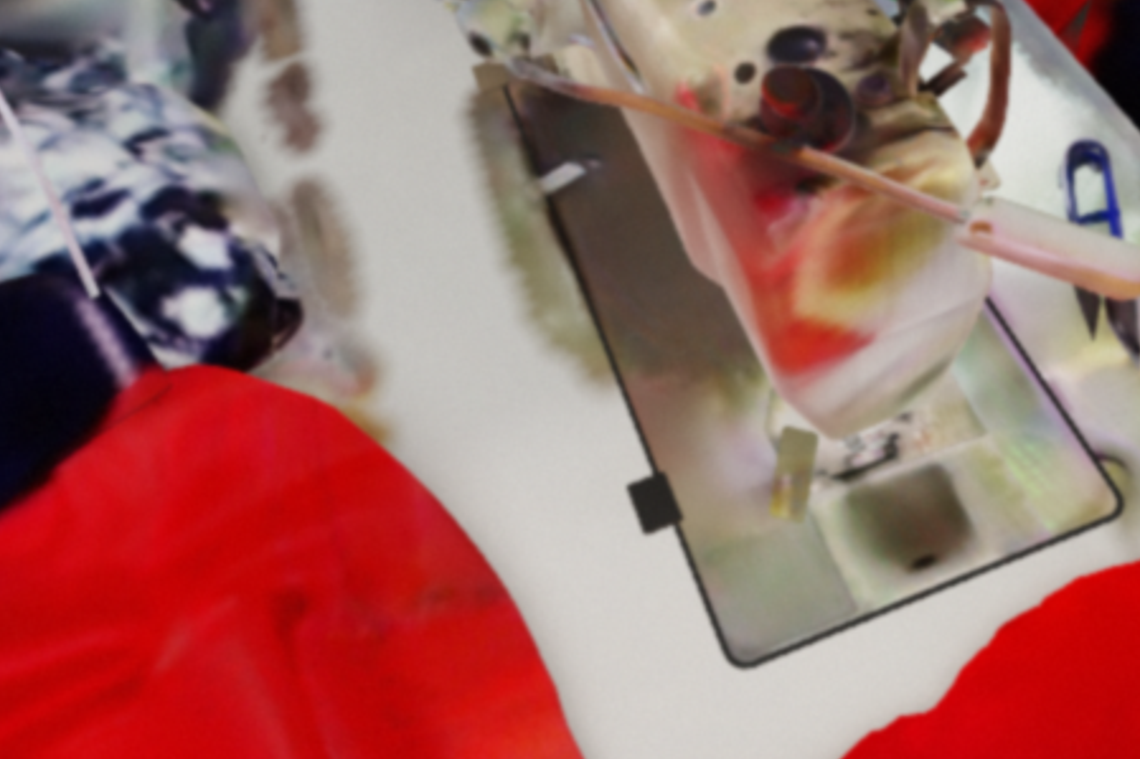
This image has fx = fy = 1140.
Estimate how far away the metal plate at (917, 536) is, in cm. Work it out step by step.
True size ≈ 8.8 cm
Edge pixels: (830, 563), (1020, 486)
Apparent size = √((1020 − 830)² + (563 − 486)²) = 205 px
Distance = focal length × true size ÷ apparent size = 1140 × 8.8 ÷ 205 = 48.9 cm
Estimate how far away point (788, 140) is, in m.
0.32
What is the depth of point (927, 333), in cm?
38.5
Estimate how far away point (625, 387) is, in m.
0.55
